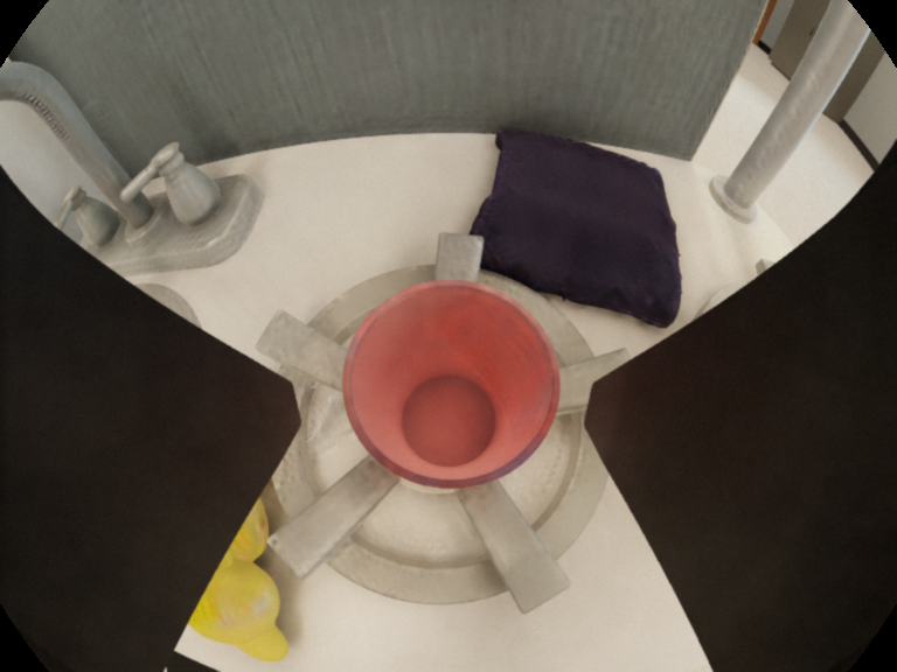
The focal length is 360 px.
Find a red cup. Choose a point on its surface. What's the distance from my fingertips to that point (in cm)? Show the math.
Where the fingertips would meet: at (441, 405), depth ≈ 7.7 cm
Red cup: at (430, 368), depth ≈ 11.2 cm
Forward = object depth − fingertip depth = 11.2 − 7.7 = 3.5 cm
Right of the fingertips ≈ -0.4 cm
Down from the fingertips ≈ -0.5 cm
Distance = √(forward² + right² + down²) = √(3.5² + (-0.4)² + (-0.5)²) = 3.6 cm
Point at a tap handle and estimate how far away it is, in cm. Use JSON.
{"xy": [185, 186], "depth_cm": 13.6}
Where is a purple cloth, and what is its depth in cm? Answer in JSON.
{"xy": [570, 247], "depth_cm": 15.3}
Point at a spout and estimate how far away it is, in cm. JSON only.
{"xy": [116, 180], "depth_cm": 12.2}
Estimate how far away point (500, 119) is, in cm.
19.1
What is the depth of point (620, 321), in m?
0.147
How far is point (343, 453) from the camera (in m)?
0.125
